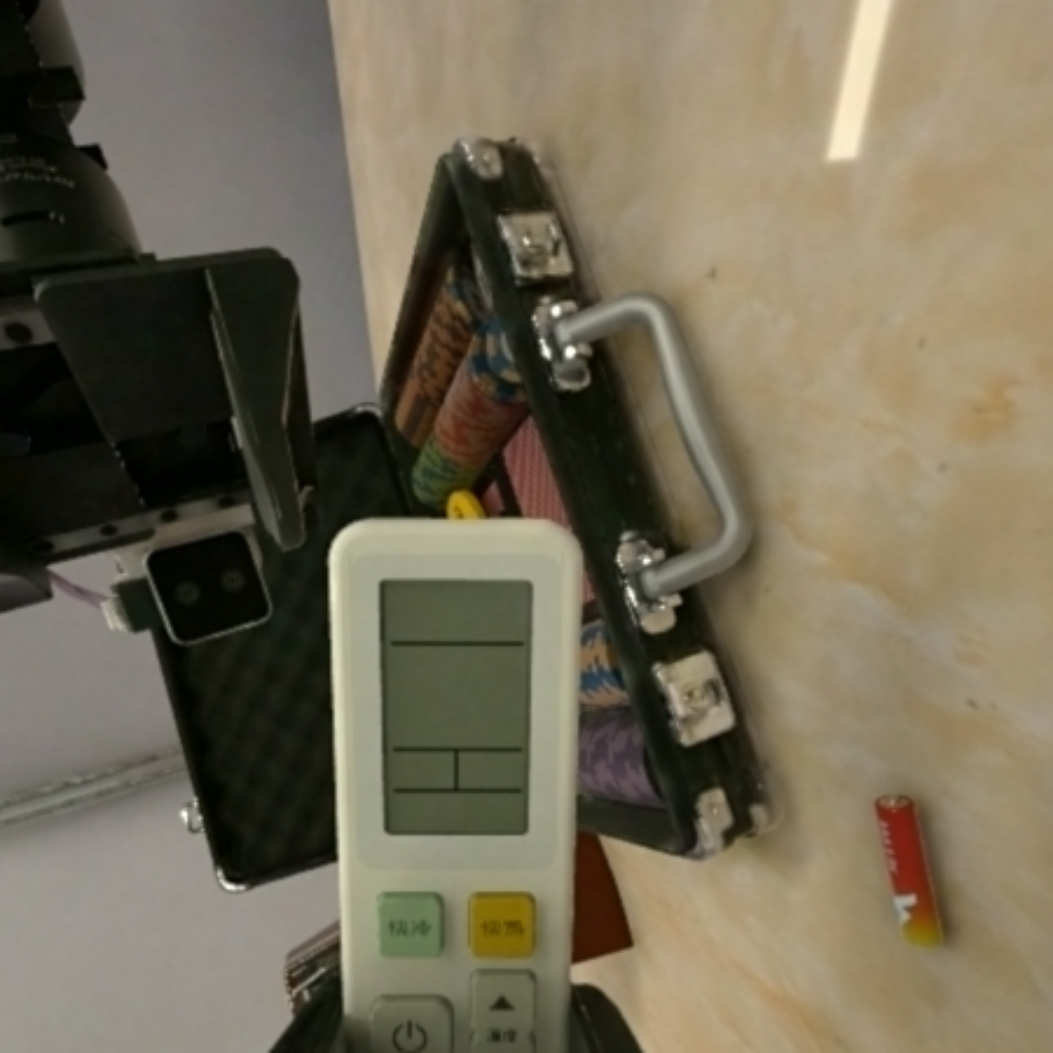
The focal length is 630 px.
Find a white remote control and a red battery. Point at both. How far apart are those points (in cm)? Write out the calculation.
White remote control: at (494, 747), depth ~ 9.2 cm
Red battery: at (911, 913), depth ~ 18.4 cm
Offset in the image plane ~ 14.1 cm
Depth offset = 18.4 - 9.2 = 9.2 cm
Distance = sqrt(offset in the image plane**2 + depth offset**2) = sqrt(14.1**2 + 9.2**2) = 16.8 cm
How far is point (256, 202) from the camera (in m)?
0.555
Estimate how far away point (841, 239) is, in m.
0.162
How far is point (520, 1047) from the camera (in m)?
0.097
